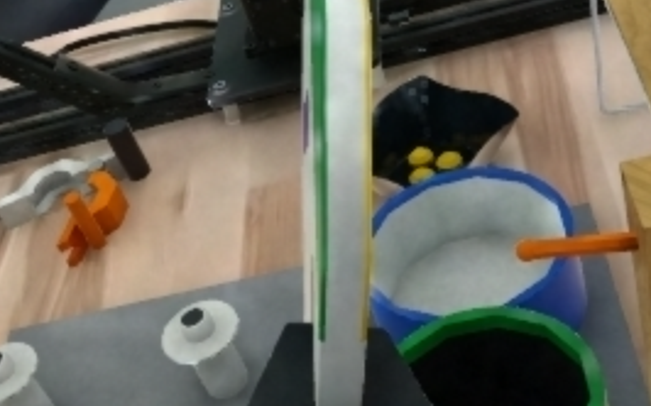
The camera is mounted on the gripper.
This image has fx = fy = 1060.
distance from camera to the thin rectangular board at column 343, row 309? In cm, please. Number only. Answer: 10.7
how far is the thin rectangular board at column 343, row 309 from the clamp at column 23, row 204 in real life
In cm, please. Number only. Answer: 64.5
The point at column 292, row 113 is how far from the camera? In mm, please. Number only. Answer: 733
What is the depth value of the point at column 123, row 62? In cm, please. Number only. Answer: 81.6
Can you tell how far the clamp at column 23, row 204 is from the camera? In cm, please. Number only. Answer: 71.7
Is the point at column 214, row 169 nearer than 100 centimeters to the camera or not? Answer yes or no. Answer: Yes.
